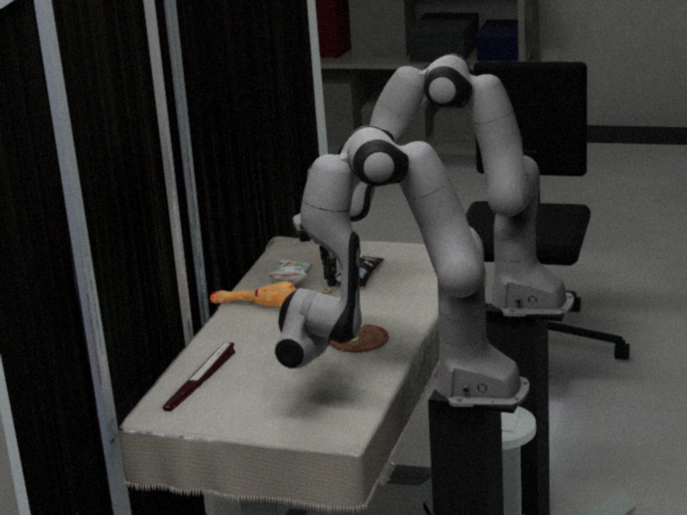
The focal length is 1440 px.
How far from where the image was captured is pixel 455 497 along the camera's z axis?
3496 millimetres

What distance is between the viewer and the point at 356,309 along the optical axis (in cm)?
326.3

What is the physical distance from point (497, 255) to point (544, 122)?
1422mm

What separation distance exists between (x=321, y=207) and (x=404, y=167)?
0.20 m

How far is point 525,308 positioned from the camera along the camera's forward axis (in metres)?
3.80

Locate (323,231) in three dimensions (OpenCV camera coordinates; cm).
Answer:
(-4.5, -5.9, 320.3)

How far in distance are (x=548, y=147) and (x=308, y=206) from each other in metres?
2.11

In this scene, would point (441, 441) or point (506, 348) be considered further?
point (506, 348)

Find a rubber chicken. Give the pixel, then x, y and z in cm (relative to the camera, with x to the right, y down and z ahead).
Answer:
(276,294), at (-18.1, 10.1, 391.2)

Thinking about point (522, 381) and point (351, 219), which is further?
point (351, 219)

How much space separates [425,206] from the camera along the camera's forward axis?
321.5cm

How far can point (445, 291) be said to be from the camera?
323.3 cm

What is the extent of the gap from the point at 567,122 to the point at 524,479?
1560 millimetres

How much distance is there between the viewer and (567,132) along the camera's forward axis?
200.49 inches

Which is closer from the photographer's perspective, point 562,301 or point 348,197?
point 348,197

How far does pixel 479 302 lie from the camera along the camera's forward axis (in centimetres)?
333.8

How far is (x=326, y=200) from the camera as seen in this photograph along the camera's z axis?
318.1cm

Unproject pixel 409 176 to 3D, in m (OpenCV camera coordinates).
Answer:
(0.146, -0.180, 3.193)
